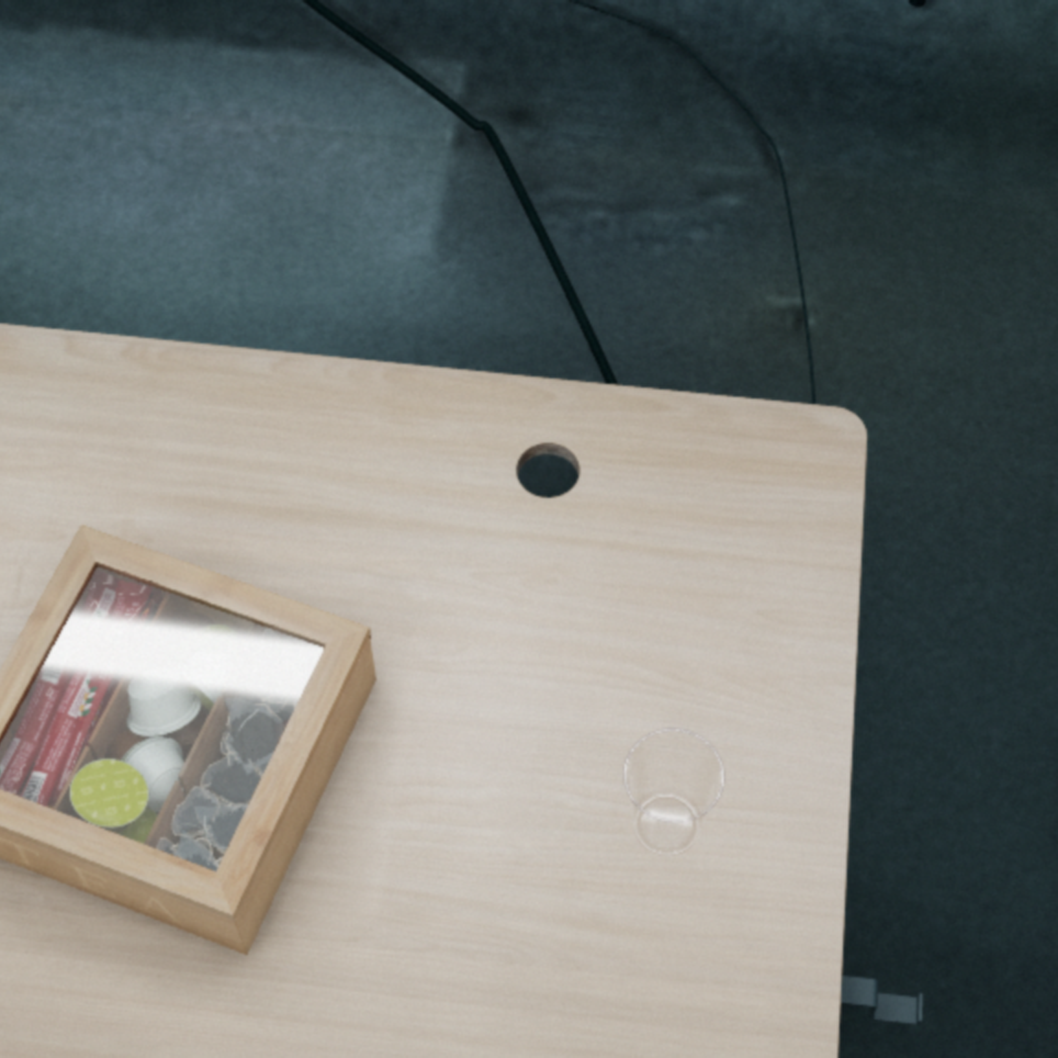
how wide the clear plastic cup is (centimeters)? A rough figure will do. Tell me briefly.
7 cm wide.
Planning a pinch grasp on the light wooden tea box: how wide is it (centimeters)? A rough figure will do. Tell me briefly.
Just about 24 cm.
